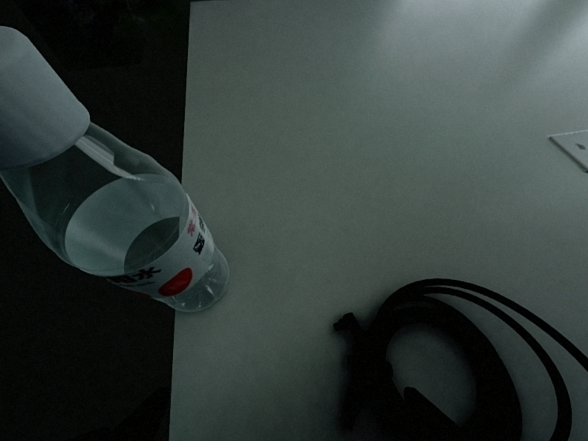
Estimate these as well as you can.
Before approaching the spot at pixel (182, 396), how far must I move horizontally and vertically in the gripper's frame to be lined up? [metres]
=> left by 0.07 metres, then down by 0.08 metres
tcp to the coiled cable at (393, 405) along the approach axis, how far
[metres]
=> 0.05 metres
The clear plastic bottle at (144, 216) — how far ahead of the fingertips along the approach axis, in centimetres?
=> 2 centimetres
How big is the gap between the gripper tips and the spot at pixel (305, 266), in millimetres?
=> 134 millimetres
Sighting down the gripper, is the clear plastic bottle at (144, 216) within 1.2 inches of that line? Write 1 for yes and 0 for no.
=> 0
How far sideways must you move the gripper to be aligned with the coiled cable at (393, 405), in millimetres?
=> right by 69 millimetres
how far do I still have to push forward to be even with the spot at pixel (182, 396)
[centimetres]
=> 7 centimetres
